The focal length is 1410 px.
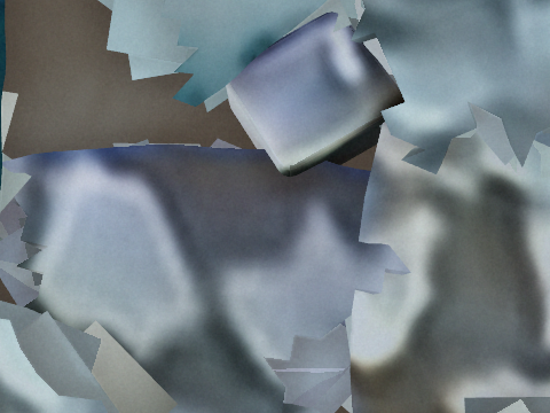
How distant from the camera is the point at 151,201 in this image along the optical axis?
0.724 feet

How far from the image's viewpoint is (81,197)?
0.721 ft

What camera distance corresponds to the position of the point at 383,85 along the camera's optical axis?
0.21m

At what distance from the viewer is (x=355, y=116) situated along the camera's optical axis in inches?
8.45

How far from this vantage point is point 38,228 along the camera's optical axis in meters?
0.22

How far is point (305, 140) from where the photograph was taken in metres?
0.21

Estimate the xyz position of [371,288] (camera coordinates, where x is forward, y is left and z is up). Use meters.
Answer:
(0.211, -0.014, -0.012)

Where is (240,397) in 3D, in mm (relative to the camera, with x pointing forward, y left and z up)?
(211, 5, -28)

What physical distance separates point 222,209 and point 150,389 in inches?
1.20

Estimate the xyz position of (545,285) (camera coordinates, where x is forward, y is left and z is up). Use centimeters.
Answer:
(21.2, -4.1, -1.2)

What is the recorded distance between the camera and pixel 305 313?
21.2cm

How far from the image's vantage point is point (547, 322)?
0.692 ft

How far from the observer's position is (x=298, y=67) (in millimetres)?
217
